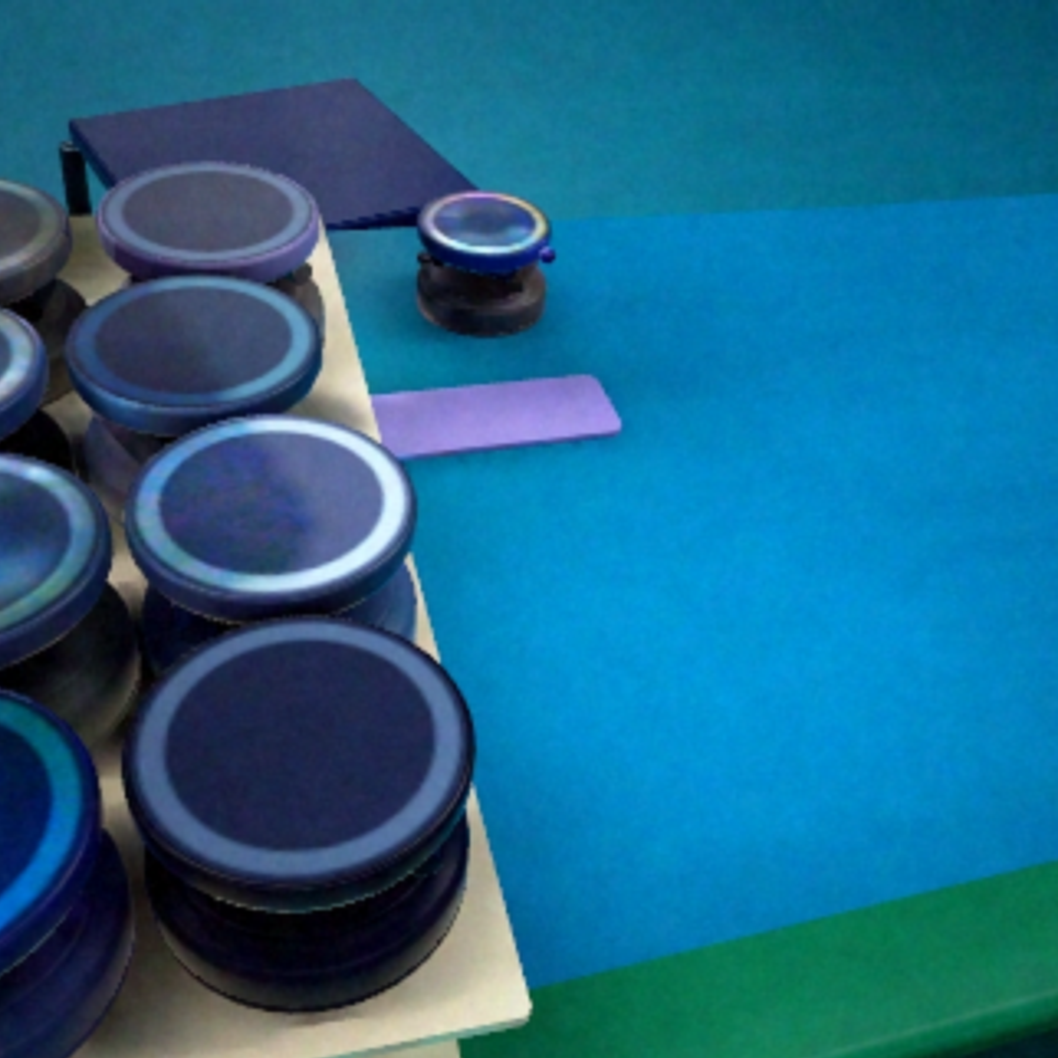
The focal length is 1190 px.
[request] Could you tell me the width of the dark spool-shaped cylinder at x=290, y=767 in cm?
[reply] 5.5
